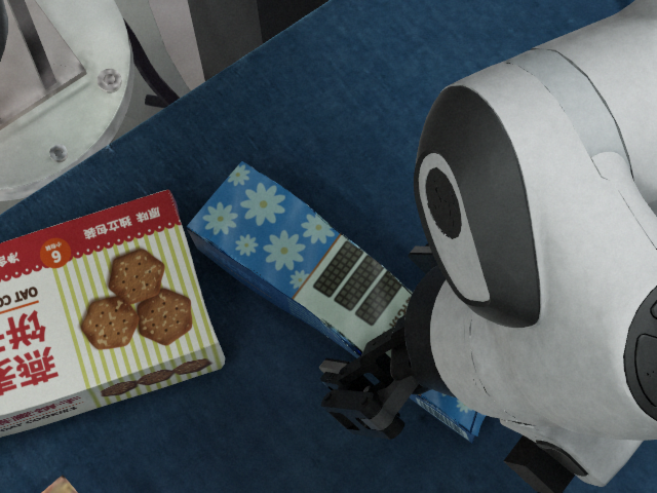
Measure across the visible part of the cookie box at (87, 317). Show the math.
Actual size: about 10.9 cm
Edges: (58, 223), (114, 402)
Apparent size = sqrt((114 - 58)^2 + (402 - 223)^2) = 188 px
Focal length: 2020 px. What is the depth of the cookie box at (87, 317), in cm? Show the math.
Depth = focal length * actual size / apparent size = 2020 * 10.9 / 188 = 117.1 cm
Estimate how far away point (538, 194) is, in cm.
85.6
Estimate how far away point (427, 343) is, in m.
1.013
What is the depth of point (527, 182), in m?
0.855
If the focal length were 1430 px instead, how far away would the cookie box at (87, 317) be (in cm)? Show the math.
Depth = focal length * actual size / apparent size = 1430 * 10.9 / 188 = 82.9 cm
